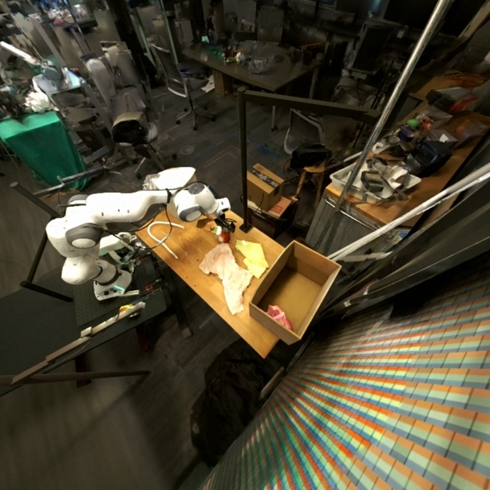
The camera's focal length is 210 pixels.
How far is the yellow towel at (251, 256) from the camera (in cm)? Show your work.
Physical size ≈ 14.1 cm
Opposite edges: (243, 261), (262, 251)
Size in pixels = √((262 - 243)² + (261 - 251)²) = 21 px
Distance from the camera = focal length · physical size / size in pixels = 210 · 14.1 / 21 = 141.0 cm
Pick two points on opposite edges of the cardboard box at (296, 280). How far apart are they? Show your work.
Physical size ≈ 46.9 cm
Opposite edges: (268, 330), (314, 250)
Size in pixels = √((314 - 268)² + (330 - 250)²) = 92 px
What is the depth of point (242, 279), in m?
1.262
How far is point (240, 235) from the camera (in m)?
1.460
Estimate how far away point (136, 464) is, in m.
1.541
